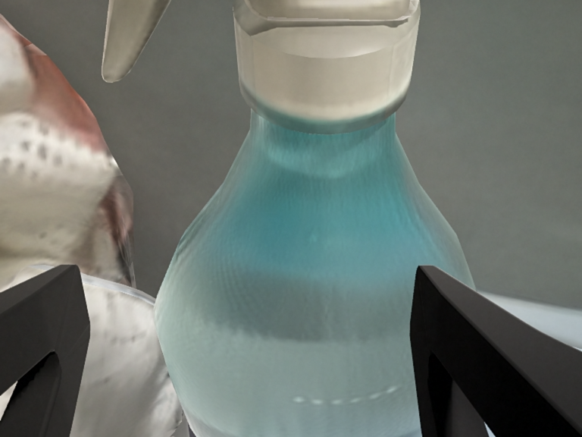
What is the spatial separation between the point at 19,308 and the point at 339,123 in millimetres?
64

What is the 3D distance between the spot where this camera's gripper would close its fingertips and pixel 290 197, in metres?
0.035

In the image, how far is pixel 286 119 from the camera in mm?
123

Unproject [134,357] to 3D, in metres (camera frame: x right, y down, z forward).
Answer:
(-0.069, 0.061, 0.293)

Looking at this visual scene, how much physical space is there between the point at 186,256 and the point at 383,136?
0.202 ft

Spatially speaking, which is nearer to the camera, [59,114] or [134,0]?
[134,0]

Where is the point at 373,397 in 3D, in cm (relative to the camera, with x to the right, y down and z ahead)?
(2.2, 4.7, 17.7)

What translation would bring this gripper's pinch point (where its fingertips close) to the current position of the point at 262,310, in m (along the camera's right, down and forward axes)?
(0.000, 0.009, 0.047)

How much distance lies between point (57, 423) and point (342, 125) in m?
0.069

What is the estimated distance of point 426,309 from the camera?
0.323 ft

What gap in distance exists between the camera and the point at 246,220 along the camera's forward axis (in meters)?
0.149

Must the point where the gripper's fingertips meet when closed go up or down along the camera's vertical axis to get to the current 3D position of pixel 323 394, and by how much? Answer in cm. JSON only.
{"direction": "down", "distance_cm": 3.3}

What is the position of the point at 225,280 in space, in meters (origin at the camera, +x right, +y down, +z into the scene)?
(-0.016, 0.015, 0.158)

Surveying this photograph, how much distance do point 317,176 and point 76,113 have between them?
0.486 ft

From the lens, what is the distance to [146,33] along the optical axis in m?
0.119

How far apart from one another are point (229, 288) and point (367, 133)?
0.053 m

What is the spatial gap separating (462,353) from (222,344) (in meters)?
0.097

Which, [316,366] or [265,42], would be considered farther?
[316,366]

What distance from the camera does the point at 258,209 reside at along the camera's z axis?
0.476 feet

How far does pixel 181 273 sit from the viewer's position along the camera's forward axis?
16.9cm

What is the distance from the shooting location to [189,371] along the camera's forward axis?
0.595 ft

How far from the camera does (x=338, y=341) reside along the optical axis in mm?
161

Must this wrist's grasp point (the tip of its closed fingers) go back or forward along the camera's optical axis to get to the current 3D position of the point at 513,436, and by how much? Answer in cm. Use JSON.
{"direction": "back", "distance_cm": 4.5}

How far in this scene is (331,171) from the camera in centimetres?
13.4

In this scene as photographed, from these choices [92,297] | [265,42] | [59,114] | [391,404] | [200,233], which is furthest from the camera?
[92,297]

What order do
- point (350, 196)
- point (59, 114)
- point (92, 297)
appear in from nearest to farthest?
1. point (350, 196)
2. point (59, 114)
3. point (92, 297)
